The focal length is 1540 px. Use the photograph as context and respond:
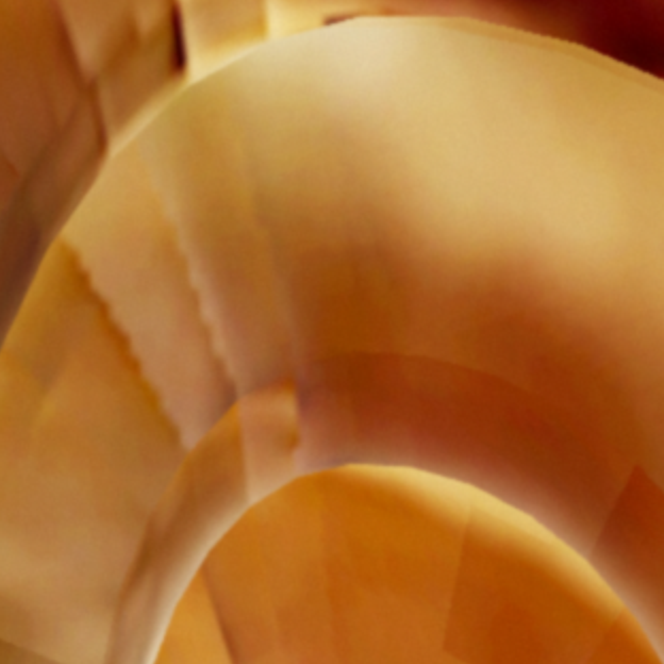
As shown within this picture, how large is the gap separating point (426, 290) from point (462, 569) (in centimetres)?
4.1

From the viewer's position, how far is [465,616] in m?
0.11

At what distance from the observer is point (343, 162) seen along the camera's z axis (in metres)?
0.08

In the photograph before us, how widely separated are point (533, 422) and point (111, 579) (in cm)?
2.2

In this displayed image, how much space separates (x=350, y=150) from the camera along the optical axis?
76mm

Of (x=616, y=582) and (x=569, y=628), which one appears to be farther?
(x=569, y=628)

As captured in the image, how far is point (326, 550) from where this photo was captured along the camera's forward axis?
0.368 feet

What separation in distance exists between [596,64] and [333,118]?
13 mm

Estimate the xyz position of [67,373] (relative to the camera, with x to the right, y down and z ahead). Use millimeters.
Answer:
(-12, 2, 72)

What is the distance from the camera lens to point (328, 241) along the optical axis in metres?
0.08

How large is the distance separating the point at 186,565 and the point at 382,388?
1.4cm

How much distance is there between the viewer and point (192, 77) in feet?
0.21

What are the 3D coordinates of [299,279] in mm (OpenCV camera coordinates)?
(-2, -3, 76)

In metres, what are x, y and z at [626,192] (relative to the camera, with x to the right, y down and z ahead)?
(0.014, -0.006, 0.072)

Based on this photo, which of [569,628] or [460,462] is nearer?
[460,462]

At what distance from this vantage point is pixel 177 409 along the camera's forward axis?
74 millimetres

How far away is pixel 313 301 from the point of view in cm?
7.6

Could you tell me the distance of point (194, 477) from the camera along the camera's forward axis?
7.6 cm
